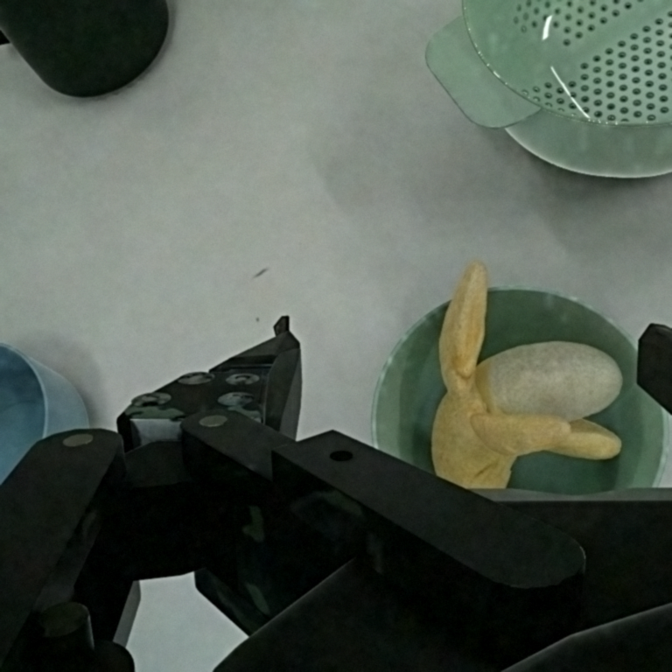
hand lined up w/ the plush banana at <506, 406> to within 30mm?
nope
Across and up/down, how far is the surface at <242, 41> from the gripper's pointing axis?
125mm left and 130mm up
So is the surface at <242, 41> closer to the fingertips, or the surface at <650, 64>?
the surface at <650, 64>
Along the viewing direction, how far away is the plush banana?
316mm
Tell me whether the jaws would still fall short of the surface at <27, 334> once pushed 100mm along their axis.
yep
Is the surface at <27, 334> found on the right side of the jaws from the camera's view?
nope
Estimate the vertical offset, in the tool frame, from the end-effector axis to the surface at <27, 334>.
76mm down
